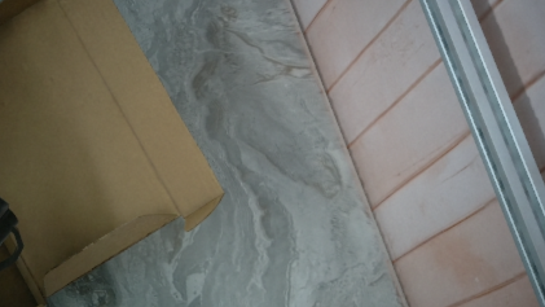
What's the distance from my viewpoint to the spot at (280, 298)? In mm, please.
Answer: 1240
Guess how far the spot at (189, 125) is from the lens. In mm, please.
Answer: 1277
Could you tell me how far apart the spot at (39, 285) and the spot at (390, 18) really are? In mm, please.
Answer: 438
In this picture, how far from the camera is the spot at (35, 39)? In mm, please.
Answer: 1161
